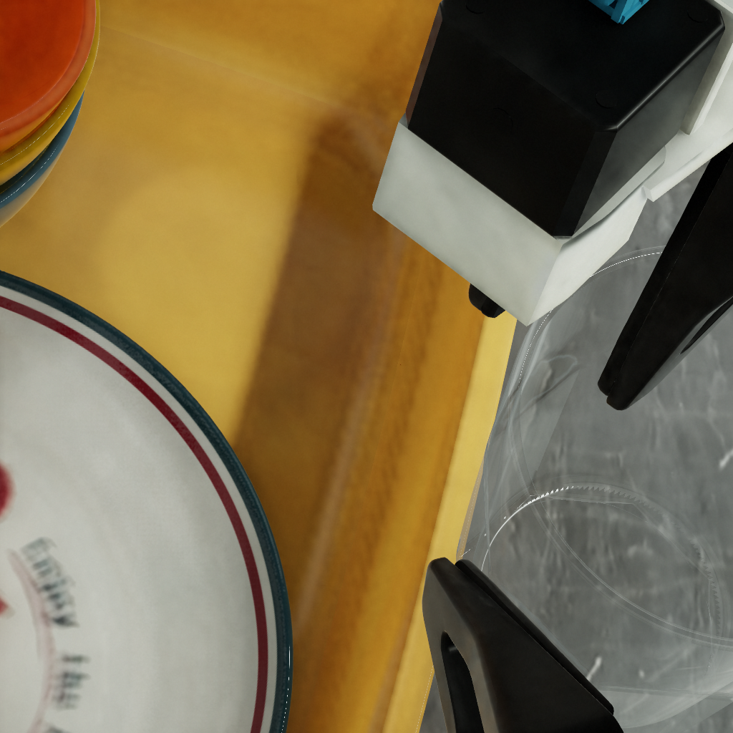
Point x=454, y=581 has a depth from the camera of 48.4 cm.
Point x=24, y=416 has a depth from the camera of 60.9 cm.
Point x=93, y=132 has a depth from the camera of 68.6 cm.
